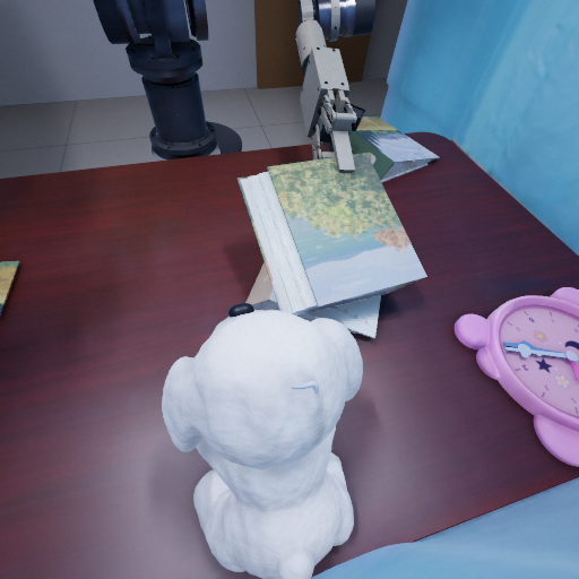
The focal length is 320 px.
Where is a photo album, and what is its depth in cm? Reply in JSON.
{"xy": [348, 255], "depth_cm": 36.1}
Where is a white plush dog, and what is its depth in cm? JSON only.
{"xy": [251, 434], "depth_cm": 15.6}
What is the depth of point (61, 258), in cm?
44.7
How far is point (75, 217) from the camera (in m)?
0.496
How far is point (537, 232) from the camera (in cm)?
52.2
